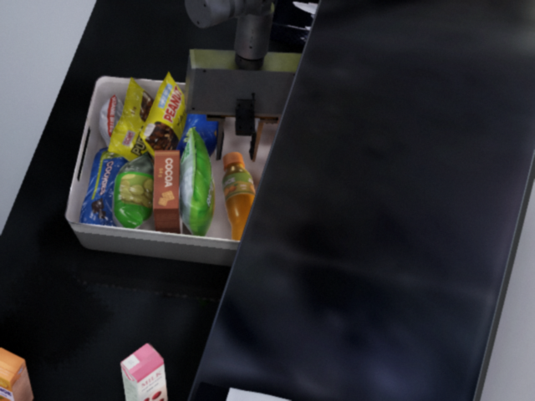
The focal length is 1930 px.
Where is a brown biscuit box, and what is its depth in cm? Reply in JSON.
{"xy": [163, 175], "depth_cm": 269.5}
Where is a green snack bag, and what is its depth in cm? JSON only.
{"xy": [193, 187], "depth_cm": 265.3}
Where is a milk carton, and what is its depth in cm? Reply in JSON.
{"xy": [141, 365], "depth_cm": 254.9}
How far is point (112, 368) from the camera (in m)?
2.682
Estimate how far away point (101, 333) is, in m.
2.711
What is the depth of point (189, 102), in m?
2.704
